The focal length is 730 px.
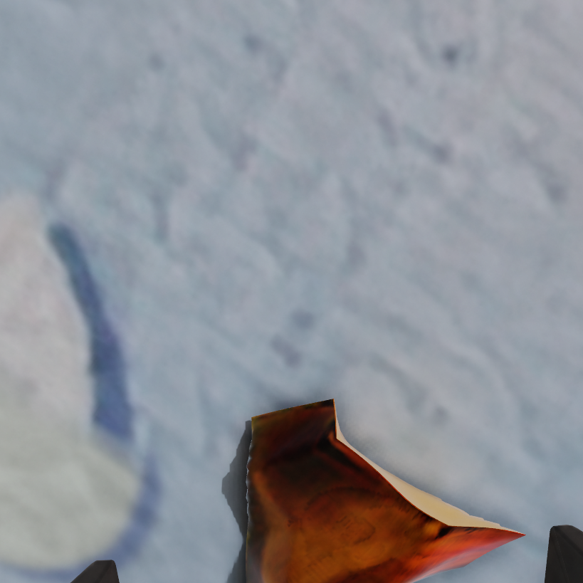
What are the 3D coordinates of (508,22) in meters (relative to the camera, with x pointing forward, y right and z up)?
(0.147, 0.043, 0.053)

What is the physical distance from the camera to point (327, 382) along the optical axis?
14.9 centimetres

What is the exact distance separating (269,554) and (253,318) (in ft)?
0.15

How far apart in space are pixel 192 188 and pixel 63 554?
8.0 centimetres

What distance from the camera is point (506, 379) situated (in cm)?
14.9

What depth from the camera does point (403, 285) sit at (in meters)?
0.15

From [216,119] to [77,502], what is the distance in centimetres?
8.3

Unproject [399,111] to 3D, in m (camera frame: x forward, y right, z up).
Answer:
(0.147, 0.022, 0.036)

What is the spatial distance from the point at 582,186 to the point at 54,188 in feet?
0.35

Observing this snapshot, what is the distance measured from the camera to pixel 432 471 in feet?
0.49

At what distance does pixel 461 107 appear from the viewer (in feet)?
0.48

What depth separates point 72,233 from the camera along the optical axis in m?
0.15

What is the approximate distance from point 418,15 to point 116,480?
112mm

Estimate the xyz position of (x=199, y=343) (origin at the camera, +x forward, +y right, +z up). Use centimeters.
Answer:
(14.9, -1.9, -1.1)

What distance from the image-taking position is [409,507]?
12.2 centimetres

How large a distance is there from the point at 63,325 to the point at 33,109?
44mm

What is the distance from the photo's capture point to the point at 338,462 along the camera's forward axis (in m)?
0.13

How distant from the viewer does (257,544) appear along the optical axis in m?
0.14
